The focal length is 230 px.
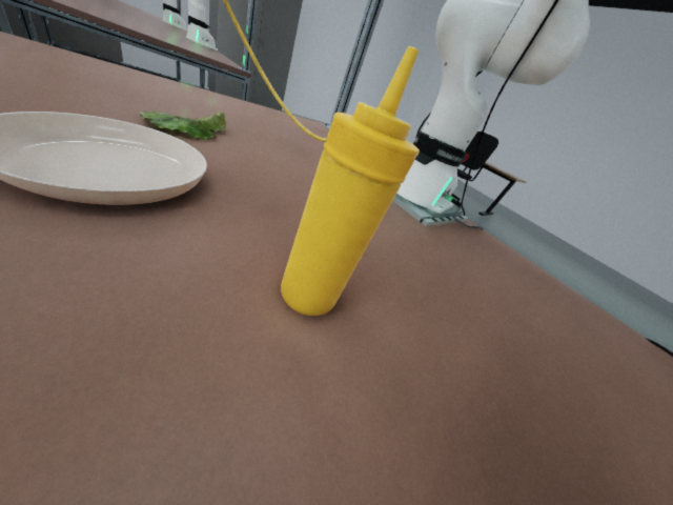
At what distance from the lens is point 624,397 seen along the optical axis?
0.990 feet

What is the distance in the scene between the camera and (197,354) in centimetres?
16.4

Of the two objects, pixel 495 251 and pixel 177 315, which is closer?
pixel 177 315

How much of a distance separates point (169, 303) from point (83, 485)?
4.11 inches

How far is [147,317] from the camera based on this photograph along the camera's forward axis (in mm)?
171

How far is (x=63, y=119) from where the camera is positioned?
0.290 metres

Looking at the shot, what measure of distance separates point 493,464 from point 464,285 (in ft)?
0.804

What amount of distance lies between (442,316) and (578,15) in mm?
515

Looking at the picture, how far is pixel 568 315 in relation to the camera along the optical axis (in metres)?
0.434

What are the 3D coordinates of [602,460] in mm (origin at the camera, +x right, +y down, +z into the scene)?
(250, 196, 216)

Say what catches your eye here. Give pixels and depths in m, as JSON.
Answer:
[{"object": "green lettuce leaf", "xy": [200, 125], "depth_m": 0.470}, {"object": "white plate", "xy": [63, 147], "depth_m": 0.279}, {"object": "yellow squeeze bottle", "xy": [344, 221], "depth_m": 0.158}]

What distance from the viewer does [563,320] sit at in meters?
0.409

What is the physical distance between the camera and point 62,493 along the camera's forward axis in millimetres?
103

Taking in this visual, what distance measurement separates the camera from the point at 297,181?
462 mm

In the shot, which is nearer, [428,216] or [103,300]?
[103,300]

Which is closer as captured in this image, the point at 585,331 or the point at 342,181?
the point at 342,181

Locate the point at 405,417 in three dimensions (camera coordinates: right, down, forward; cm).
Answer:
(5.5, 13.1, 18.2)

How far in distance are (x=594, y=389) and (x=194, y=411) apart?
1.474 ft
